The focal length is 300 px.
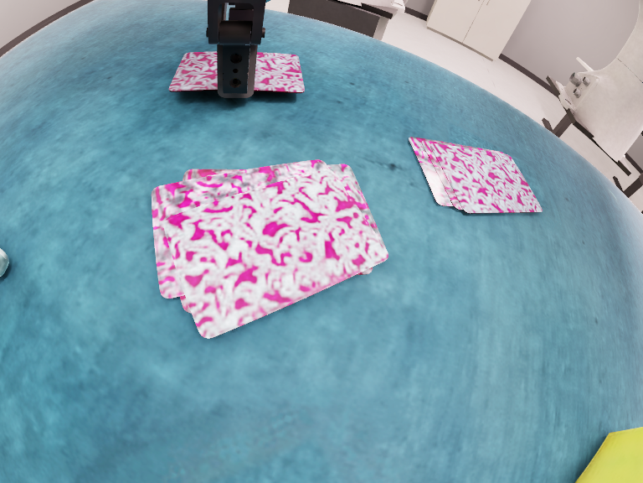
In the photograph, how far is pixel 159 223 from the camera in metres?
0.120

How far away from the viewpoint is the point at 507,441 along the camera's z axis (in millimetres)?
101

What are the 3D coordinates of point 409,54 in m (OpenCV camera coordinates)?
(0.096, -0.203, 0.277)

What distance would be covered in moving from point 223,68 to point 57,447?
193 mm

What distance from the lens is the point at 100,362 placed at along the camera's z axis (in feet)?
0.287

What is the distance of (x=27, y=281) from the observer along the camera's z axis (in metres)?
0.092

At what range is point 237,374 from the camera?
0.326 ft

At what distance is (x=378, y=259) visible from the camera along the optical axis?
133 millimetres

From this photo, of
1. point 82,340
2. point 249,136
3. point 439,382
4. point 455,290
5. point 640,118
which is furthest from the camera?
point 640,118

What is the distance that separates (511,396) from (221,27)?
8.50 inches

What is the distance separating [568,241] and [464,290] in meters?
0.130

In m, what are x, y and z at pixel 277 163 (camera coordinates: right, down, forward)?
(-0.023, -0.041, 0.153)

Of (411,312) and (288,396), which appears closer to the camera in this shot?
(288,396)

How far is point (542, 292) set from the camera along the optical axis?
14.9cm

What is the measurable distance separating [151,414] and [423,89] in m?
0.289

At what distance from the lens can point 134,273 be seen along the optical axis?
108 millimetres

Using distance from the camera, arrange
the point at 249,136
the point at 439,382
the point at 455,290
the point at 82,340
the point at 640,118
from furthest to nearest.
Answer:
1. the point at 640,118
2. the point at 249,136
3. the point at 455,290
4. the point at 439,382
5. the point at 82,340

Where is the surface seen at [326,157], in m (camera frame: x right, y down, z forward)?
(0.003, -0.046, 0.162)

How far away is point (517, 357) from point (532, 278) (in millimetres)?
53

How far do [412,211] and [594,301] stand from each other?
0.164 metres

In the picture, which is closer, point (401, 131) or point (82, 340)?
point (82, 340)

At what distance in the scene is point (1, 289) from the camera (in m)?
0.085
